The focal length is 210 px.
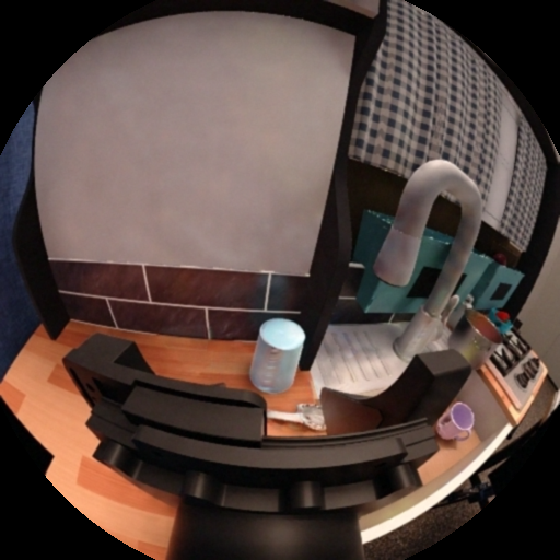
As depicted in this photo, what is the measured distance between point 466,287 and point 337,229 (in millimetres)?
288

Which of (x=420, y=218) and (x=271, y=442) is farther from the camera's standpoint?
(x=420, y=218)

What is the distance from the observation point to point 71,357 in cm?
3.4

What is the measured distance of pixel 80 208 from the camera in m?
0.133

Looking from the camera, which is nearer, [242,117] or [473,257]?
[242,117]

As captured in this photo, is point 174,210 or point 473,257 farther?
point 473,257

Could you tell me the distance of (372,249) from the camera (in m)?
0.231

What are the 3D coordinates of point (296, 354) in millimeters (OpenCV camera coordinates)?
(14, 63, 169)

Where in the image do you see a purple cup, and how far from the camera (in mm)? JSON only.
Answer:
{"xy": [452, 424], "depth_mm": 182}

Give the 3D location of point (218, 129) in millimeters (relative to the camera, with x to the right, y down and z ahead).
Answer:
(-47, -115, 128)

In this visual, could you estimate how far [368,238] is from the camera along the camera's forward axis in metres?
0.241

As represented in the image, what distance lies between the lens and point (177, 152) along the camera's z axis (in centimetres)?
13.2

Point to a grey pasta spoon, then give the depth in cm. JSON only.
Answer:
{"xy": [306, 417], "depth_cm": 16.6}

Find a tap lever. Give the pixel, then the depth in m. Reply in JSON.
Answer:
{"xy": [446, 312], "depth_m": 0.232}

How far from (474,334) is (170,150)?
0.429 meters

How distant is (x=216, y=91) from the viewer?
0.110 meters

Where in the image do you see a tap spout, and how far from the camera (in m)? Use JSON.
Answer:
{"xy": [400, 245], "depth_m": 0.141}

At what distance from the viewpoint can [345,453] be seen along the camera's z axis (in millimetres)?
25

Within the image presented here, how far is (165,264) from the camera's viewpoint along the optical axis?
0.590ft

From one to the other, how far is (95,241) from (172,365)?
0.503 feet

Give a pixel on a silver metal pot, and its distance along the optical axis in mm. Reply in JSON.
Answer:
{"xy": [467, 338], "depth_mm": 225}

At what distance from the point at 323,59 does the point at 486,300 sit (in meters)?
0.500
